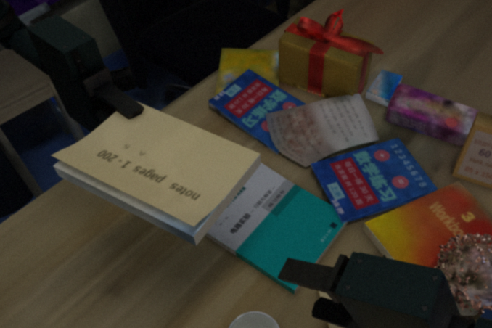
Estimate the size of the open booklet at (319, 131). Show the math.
Actual size ~ 23.0 cm
Edge pixels: (273, 143), (371, 119)
Size in pixels = sqrt((371 - 273)**2 + (143 - 119)**2) = 101 px
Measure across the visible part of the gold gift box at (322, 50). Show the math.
Actual size ~ 22.9 cm
Edge pixels: (284, 30), (368, 75)
Size in pixels = sqrt((368 - 284)**2 + (75 - 30)**2) = 95 px
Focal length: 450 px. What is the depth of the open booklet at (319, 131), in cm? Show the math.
Distance from the camera = focal length * actual size / size in pixels = 450 * 23.0 / 101 = 102.5 cm
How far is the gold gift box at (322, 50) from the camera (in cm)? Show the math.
Distance from the camera = focal length * actual size / size in pixels = 450 * 22.9 / 95 = 108.5 cm
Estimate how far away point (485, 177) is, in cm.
93.8
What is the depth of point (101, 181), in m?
0.510
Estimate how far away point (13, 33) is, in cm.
66.4
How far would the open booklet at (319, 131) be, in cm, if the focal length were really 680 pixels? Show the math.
Distance from the camera = focal length * actual size / size in pixels = 680 * 23.0 / 101 = 154.9 cm
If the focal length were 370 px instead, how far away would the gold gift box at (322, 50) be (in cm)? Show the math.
Distance from the camera = focal length * actual size / size in pixels = 370 * 22.9 / 95 = 89.2 cm
